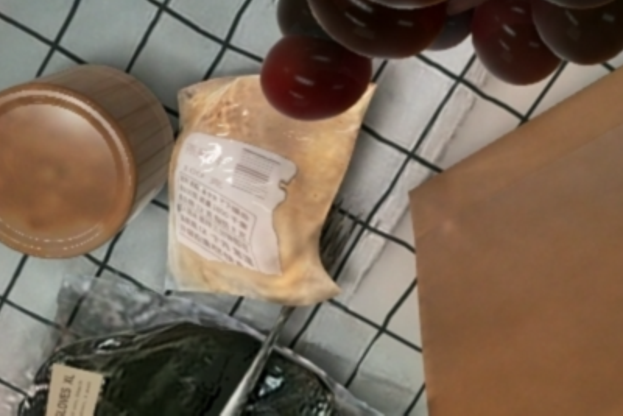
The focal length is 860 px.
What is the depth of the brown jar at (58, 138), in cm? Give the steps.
True size: about 8.3 cm
Opposite edges: (37, 78), (97, 247)
Apparent size = sqrt((97 - 37)^2 + (247 - 78)^2) = 179 px
Depth = focal length * true size / apparent size = 860 * 8.3 / 179 = 39.9 cm
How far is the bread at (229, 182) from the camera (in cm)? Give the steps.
True size: about 8.2 cm
Opposite edges: (168, 176), (334, 194)
Apparent size = sqrt((334 - 168)^2 + (194 - 176)^2) = 167 px
Depth = focal length * true size / apparent size = 860 * 8.2 / 167 = 42.2 cm
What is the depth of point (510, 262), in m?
0.328
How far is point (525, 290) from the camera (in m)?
0.300
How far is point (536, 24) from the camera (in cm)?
13.4
